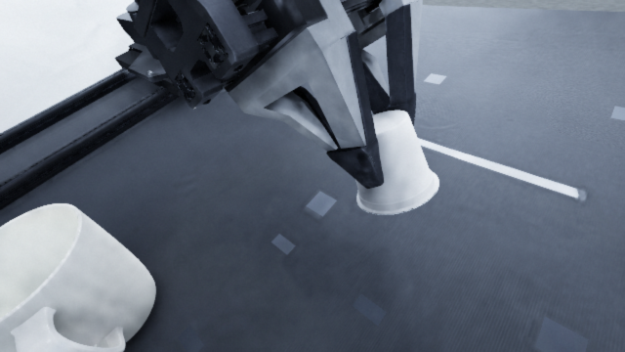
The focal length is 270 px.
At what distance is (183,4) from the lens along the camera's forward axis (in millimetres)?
79

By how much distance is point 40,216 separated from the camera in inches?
7.08

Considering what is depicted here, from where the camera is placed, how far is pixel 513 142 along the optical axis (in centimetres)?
24.3

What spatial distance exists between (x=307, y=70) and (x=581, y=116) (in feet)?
0.932

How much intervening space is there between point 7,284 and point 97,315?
72mm

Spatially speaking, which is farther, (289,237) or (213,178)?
(213,178)

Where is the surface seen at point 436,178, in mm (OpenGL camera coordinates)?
(73, -1, -161)

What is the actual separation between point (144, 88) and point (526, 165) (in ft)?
1.886

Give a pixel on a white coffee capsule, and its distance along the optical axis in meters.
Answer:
[410,166], 0.143 meters

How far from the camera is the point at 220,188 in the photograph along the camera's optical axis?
28.1 cm

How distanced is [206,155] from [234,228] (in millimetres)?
120

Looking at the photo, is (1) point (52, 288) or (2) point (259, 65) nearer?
(2) point (259, 65)

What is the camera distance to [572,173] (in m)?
0.211

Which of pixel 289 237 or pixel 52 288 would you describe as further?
pixel 289 237

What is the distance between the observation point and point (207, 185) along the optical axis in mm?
288

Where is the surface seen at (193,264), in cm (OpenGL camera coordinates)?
(-9.8, -7.3, -22.7)

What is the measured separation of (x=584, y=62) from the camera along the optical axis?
29.4 centimetres

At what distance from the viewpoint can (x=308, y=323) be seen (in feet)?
0.587
